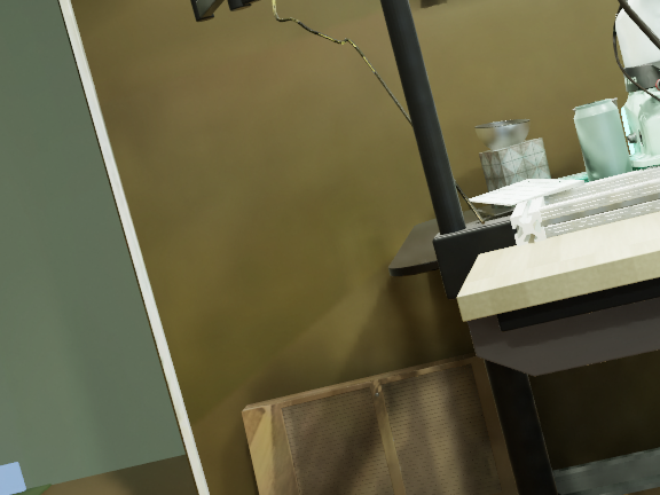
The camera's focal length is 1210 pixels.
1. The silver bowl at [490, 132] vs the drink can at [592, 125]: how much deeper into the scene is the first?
0.87 m
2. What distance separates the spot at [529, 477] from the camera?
2.44 m
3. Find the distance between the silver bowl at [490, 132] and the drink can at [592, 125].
0.87 m
